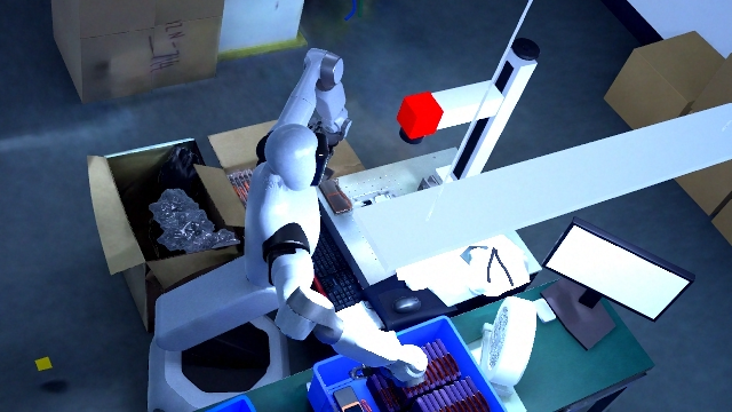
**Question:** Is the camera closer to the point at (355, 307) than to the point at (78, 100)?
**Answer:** yes

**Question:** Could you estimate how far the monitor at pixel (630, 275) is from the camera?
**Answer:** 2.9 meters

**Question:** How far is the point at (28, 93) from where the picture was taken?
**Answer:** 4.1 meters

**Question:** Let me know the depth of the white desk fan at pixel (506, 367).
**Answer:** 2.6 meters

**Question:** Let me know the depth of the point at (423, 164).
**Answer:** 3.3 meters

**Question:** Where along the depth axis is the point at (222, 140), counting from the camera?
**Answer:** 3.4 meters

